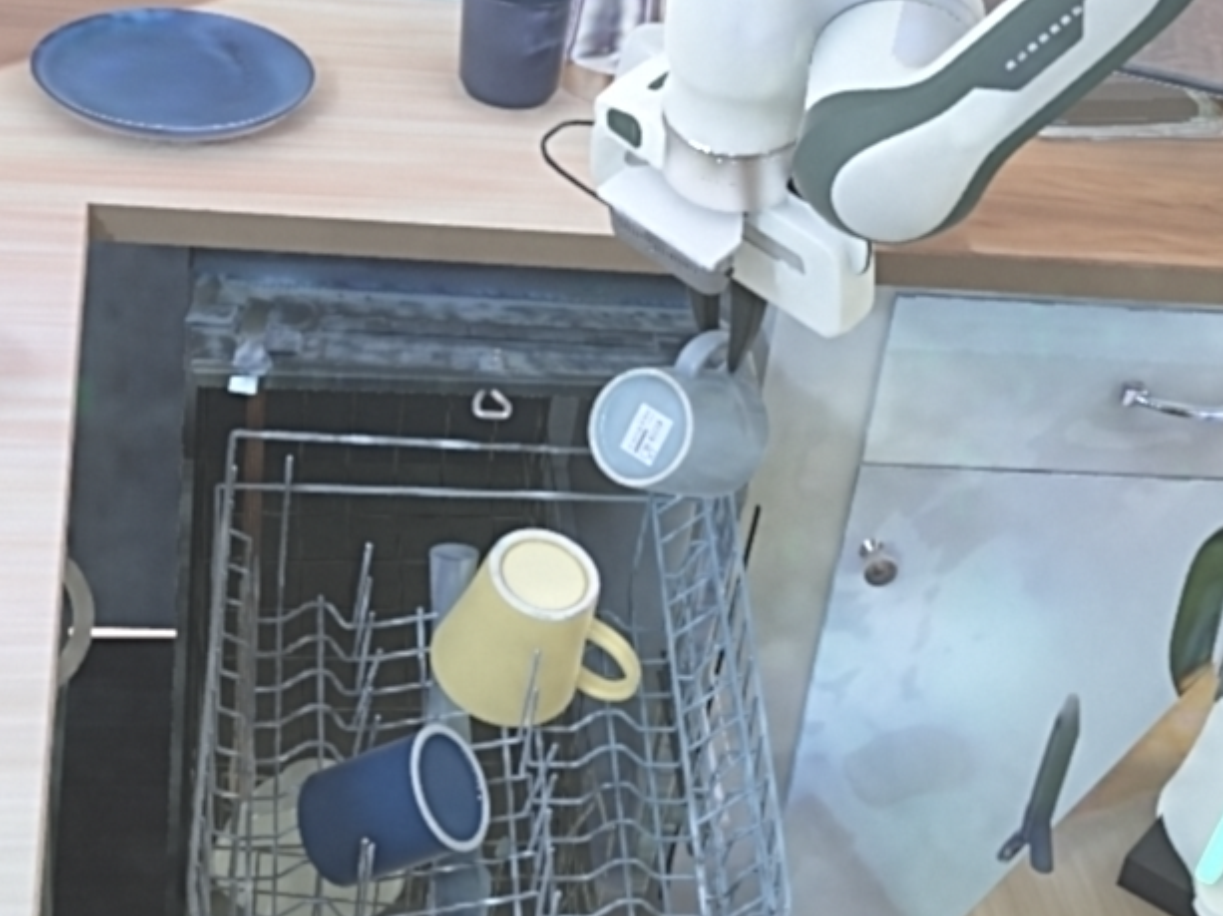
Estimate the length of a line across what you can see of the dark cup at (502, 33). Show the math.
Actual span ≈ 8.4 cm
Edges: (459, 29), (568, 41)
Span in the image = √((568 - 459)² + (41 - 29)²) = 110 px
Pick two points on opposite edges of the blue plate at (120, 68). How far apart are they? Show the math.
Actual span ≈ 20.6 cm
Edges: (32, 74), (315, 74)
Span in the image = 315 - 32 = 283 px
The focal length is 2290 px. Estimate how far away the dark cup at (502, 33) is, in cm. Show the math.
Distance from the camera = focal length · actual span / span in the image = 2290 · 8.4 / 110 = 174.9 cm
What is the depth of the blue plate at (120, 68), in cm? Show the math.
Distance from the camera = focal length · actual span / span in the image = 2290 · 20.6 / 283 = 166.7 cm
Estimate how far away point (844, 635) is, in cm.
188.3
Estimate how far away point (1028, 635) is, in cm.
190.9
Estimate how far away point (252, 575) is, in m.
1.639
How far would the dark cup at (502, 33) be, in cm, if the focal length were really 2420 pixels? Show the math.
Distance from the camera = focal length · actual span / span in the image = 2420 · 8.4 / 110 = 184.8 cm
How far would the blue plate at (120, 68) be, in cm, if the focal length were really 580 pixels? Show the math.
Distance from the camera = focal length · actual span / span in the image = 580 · 20.6 / 283 = 42.2 cm
